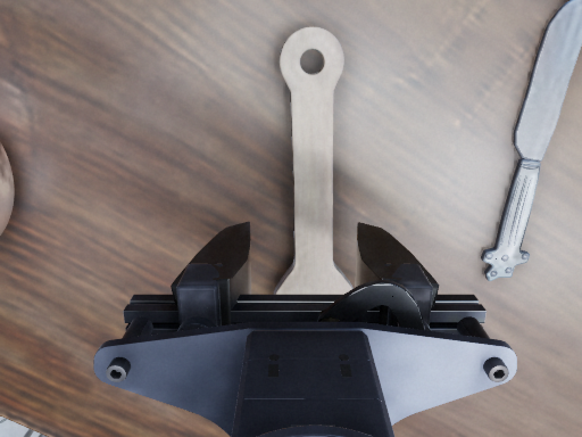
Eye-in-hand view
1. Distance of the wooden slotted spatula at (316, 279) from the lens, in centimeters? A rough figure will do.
21
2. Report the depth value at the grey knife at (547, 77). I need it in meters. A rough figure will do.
0.19
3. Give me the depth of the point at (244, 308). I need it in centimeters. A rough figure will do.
13
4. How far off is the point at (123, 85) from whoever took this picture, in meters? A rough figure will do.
0.19
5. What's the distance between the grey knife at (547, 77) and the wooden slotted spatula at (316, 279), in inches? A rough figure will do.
5
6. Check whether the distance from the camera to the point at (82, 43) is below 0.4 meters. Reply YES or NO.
YES
